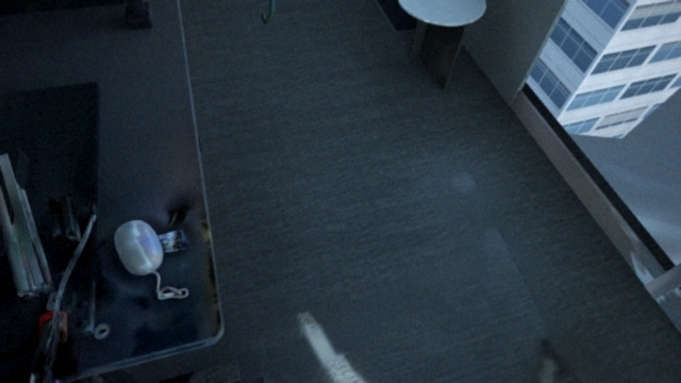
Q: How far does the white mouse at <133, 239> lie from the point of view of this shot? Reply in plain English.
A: In camera coordinates, the white mouse at <133, 239> has a depth of 59.0 cm.
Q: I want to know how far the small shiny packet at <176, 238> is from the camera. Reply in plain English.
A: Measured from the camera, the small shiny packet at <176, 238> is 61.6 cm away.
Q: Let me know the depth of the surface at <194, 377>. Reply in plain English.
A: In camera coordinates, the surface at <194, 377> has a depth of 125.1 cm.
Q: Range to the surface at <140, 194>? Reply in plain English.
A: The surface at <140, 194> lies at roughly 66.7 cm from the camera.
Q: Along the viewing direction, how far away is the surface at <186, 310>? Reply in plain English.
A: The distance between the lens and the surface at <186, 310> is 57.2 cm.
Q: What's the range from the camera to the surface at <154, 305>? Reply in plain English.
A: The distance from the camera to the surface at <154, 305> is 57.3 cm.
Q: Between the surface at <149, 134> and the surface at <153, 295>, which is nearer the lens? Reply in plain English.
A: Between the surface at <153, 295> and the surface at <149, 134>, the lens is nearest to the surface at <153, 295>.
